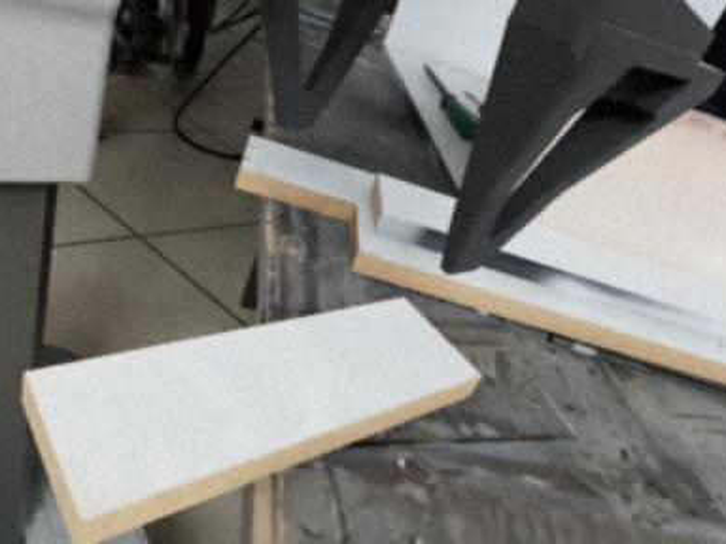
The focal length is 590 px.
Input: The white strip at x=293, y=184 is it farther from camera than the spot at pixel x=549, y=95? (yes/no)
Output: yes
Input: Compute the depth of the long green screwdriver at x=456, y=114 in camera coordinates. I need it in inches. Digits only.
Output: 24.4
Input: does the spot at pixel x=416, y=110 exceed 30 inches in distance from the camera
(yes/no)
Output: no
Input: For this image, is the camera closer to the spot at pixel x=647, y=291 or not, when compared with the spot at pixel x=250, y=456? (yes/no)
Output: no
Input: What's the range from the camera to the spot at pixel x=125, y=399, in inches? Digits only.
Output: 8.0
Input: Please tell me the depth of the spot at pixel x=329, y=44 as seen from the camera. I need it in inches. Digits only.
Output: 8.4
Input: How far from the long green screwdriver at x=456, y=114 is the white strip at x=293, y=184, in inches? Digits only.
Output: 11.4
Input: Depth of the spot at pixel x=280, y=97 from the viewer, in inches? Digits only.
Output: 8.2
